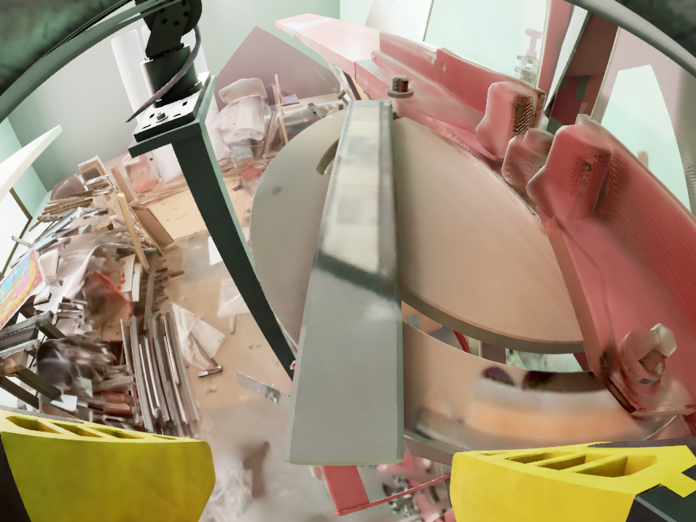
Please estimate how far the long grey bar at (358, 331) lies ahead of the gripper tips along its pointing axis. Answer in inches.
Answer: 1.3 in
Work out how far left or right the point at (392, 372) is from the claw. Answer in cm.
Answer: 1.8 cm to the right
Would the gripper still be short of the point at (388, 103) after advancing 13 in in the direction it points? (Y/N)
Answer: N
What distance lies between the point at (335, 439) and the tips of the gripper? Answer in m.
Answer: 0.014 m
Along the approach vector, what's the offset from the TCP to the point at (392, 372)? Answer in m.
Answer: 0.025 m
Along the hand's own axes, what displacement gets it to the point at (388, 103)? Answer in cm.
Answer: 2.4 cm to the right, then 19.7 cm up, then 15.1 cm forward
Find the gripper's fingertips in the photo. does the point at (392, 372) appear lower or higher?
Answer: higher
